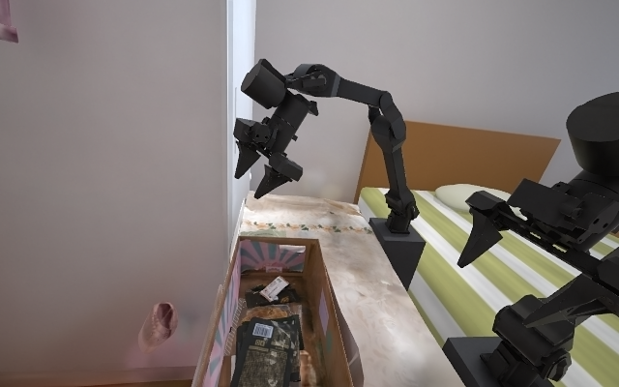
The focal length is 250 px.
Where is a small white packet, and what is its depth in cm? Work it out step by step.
Location: (270, 292)
Edge pixels: (265, 296), (283, 278)
Span in the image = √((283 - 265)² + (296 - 278)²) = 25 px
Physical span ≈ 5.1 cm
Distance = focal length · physical span / span in the image = 250 · 5.1 / 25 = 51.0 cm
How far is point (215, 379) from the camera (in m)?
0.34
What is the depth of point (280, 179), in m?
0.49
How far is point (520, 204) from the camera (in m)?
0.26
